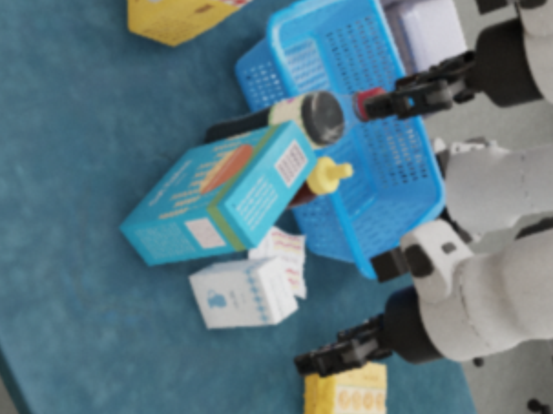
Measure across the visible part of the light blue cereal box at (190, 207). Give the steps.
Actual size ≈ 20.2 cm
Endpoints: (120, 228), (310, 172)
Apparent size = √((310 − 120)² + (228 − 172)²) = 198 px
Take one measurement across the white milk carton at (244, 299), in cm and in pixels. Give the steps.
Actual size ≈ 7.1 cm
Endpoints: (239, 261), (248, 326)
Apparent size = √((248 − 239)² + (326 − 261)²) = 66 px
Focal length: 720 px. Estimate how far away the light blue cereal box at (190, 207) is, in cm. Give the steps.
Distance = focal length × actual size / apparent size = 720 × 20.2 / 198 = 73.5 cm
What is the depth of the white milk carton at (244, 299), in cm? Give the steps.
Distance = focal length × actual size / apparent size = 720 × 7.1 / 66 = 77.5 cm
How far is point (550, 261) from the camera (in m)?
0.57
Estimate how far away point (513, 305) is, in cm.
58.8
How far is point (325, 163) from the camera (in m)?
0.79
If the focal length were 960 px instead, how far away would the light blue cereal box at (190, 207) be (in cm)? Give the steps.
Distance = focal length × actual size / apparent size = 960 × 20.2 / 198 = 97.9 cm
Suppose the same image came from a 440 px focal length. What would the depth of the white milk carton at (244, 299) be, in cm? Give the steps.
Distance = focal length × actual size / apparent size = 440 × 7.1 / 66 = 47.3 cm
